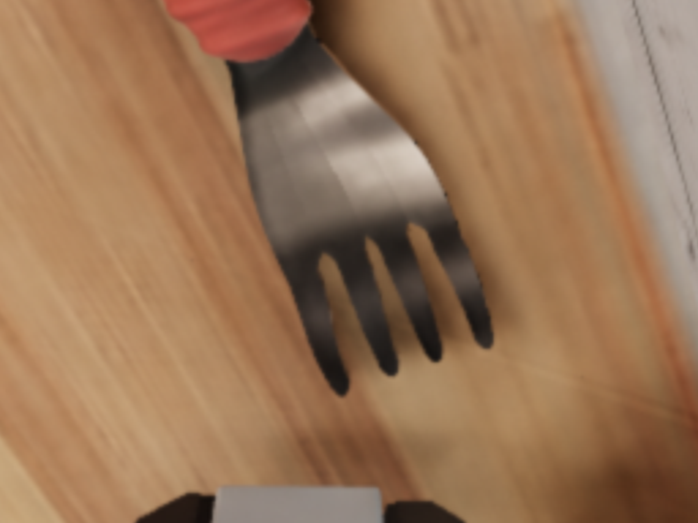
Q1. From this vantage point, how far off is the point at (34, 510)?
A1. 15 centimetres

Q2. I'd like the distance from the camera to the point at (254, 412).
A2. 14 centimetres

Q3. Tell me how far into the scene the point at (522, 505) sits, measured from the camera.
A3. 15 centimetres

